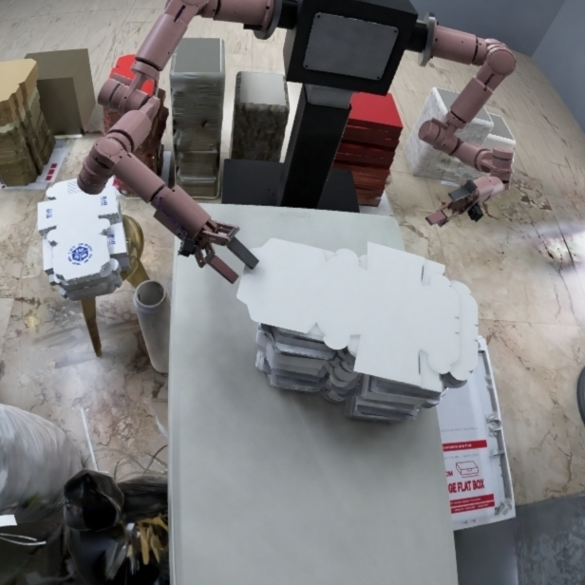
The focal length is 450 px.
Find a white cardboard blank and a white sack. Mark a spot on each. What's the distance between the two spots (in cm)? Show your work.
White cardboard blank: at (294, 293), depth ≈ 74.1 cm
White sack: at (9, 464), depth ≈ 93.0 cm
Gap in the image plane ≈ 77.9 cm
Depth gap = 93.0 − 74.1 = 18.9 cm
Total distance = √(gap in the image plane² + depth gap²) = √(77.9² + 18.9²) = 80.2 cm
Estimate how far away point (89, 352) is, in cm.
168.9
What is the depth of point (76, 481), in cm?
94.5
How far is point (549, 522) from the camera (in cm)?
164.5
